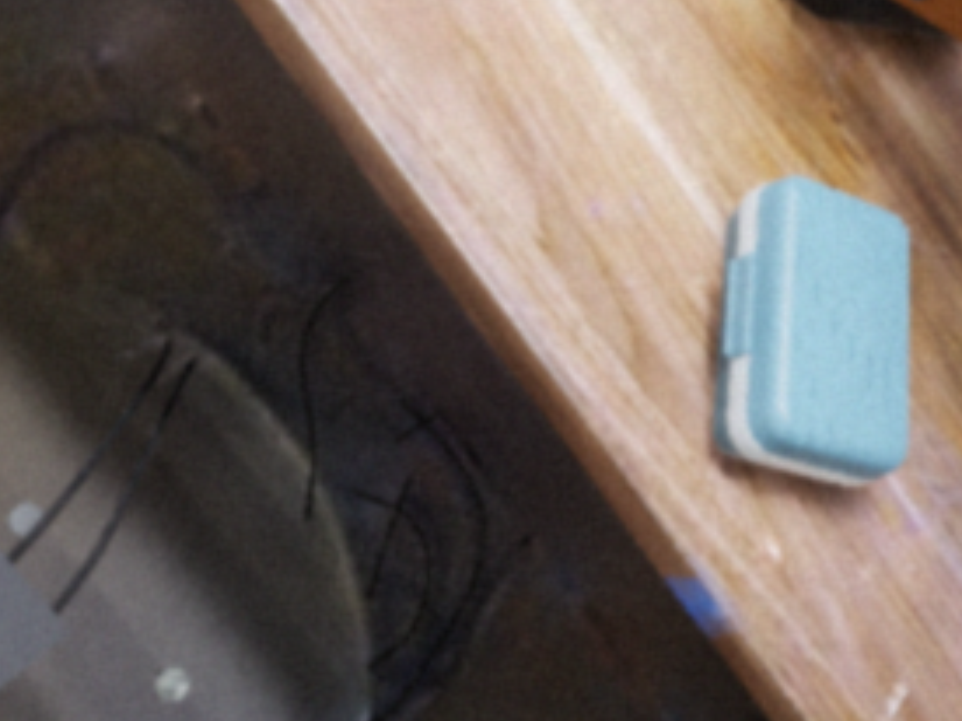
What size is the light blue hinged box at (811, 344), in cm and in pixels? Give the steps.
True size ≈ 12.1 cm
Opposite edges: (811, 178), (811, 476)
Size in the image = 476 - 178 = 298 px
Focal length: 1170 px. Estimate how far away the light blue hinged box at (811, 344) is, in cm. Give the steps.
Distance from the camera = focal length × true size / size in the image = 1170 × 12.1 / 298 = 47.5 cm
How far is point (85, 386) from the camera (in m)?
1.190
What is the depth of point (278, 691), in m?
1.210
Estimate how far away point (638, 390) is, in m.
0.469
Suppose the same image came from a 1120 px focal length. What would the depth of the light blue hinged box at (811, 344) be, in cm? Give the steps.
Distance from the camera = focal length × true size / size in the image = 1120 × 12.1 / 298 = 45.5 cm
